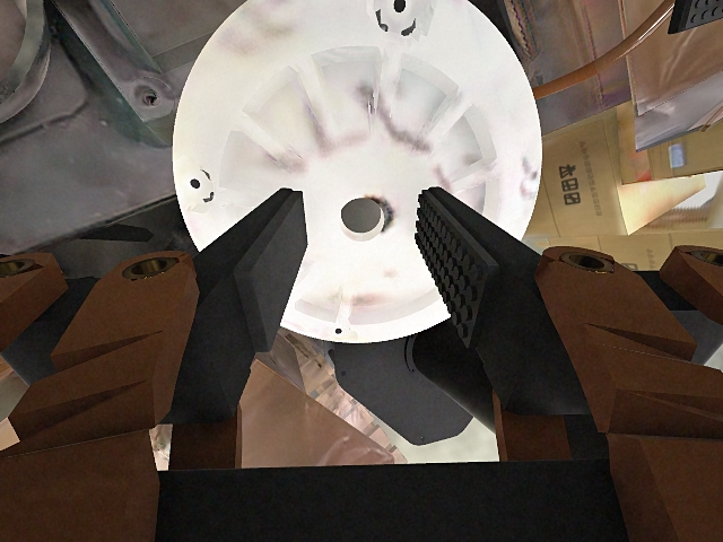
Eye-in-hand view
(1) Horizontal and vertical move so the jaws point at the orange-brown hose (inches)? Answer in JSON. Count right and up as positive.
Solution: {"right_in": 7.8, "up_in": 3.4}
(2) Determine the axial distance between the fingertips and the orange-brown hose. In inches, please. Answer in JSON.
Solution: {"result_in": 5.1}
